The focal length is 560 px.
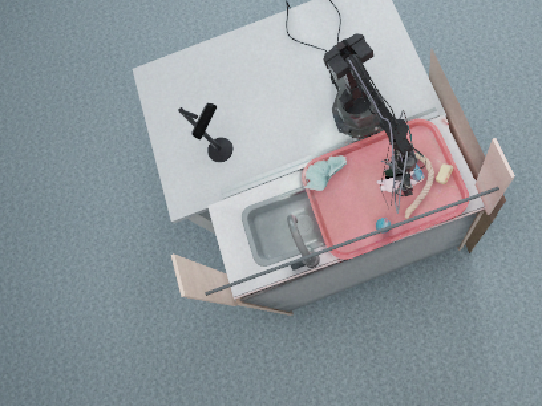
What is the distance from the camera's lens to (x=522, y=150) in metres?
2.188

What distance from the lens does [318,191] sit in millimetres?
1579

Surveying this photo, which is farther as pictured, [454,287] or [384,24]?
[454,287]

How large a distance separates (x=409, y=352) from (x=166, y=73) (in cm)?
134.4

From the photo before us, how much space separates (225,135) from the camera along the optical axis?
1714 millimetres

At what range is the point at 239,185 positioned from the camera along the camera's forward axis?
5.371 ft

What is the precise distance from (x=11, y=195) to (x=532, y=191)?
228.1cm

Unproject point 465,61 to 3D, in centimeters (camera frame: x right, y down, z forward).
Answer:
(85.9, -62.3, 233.2)

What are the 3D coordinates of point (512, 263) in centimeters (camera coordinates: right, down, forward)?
(93.8, 23.8, 210.4)

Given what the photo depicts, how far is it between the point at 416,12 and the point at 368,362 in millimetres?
1539

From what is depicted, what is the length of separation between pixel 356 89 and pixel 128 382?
1571mm

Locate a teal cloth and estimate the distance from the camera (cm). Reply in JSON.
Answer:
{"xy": [323, 175], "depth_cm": 158.5}

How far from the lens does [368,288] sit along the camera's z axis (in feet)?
7.271

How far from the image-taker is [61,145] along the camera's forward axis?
2.699m

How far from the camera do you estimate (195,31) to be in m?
2.686

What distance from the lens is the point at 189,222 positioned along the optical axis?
246.1cm

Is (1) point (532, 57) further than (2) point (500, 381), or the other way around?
(1) point (532, 57)

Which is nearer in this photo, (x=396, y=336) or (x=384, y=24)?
(x=384, y=24)
